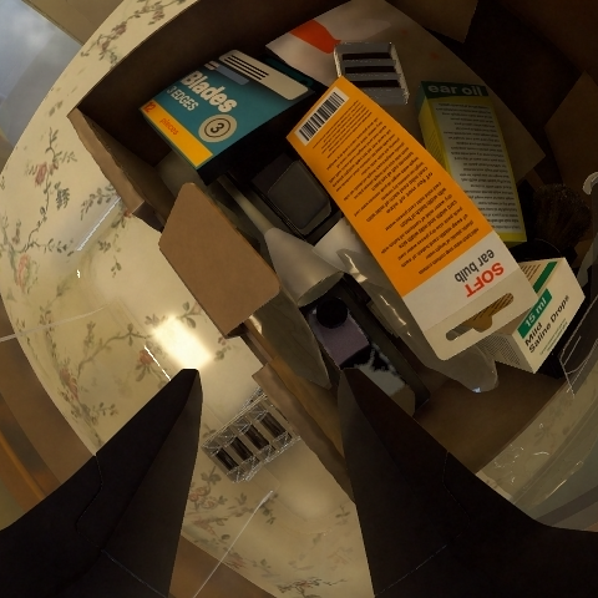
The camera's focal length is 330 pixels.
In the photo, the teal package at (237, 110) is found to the left of the gripper.
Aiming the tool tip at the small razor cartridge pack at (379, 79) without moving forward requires 7.4 centimetres to the right and 10.4 centimetres up.
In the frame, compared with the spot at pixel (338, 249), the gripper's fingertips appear lower.
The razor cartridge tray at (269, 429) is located 13.9 centimetres from the end effector's fingertips.
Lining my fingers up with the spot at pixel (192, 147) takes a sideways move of 4.0 centimetres to the left.
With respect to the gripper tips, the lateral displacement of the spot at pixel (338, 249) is 3.5 centimetres to the right.
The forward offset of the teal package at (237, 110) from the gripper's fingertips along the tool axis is 13.1 centimetres.
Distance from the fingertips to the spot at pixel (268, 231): 12.4 centimetres.
